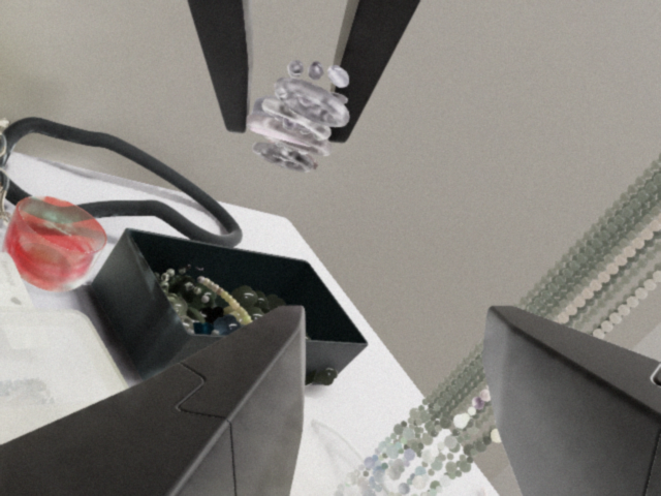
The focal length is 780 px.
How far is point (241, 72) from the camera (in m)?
0.15
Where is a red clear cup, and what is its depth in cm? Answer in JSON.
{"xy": [61, 253], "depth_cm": 35.2}
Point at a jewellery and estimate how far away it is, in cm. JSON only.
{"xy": [298, 111], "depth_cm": 13.4}
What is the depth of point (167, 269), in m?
0.41
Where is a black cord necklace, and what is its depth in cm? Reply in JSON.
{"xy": [12, 190], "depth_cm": 38.4}
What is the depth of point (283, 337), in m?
0.10
